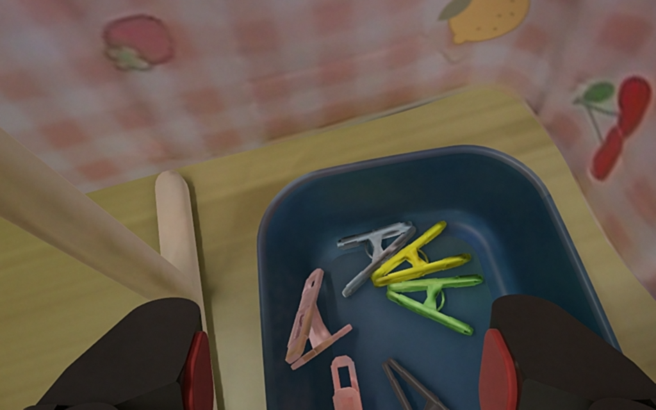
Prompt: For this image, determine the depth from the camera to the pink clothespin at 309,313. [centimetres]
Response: Close to 26.4 cm.

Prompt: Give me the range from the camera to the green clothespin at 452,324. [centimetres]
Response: Estimated at 28.2 cm.

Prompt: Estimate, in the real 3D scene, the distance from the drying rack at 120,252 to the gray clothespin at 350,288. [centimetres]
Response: Roughly 14.0 cm in a straight line.

